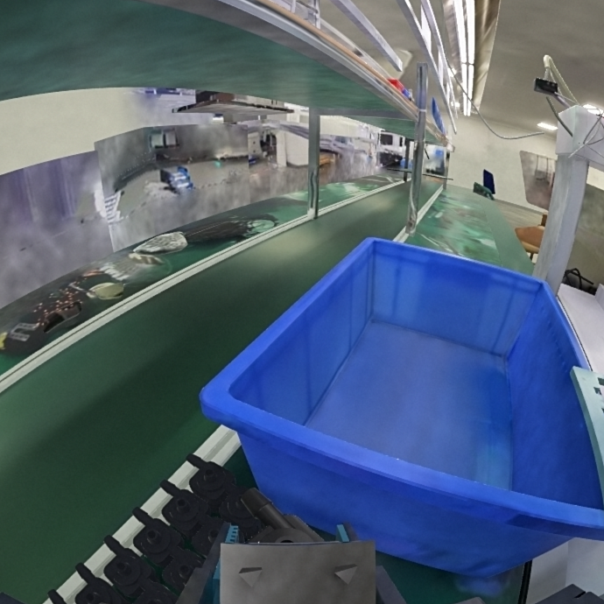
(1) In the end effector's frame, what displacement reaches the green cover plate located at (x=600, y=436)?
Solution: Right 0.252 m, then up 0.022 m, then forward 0.019 m
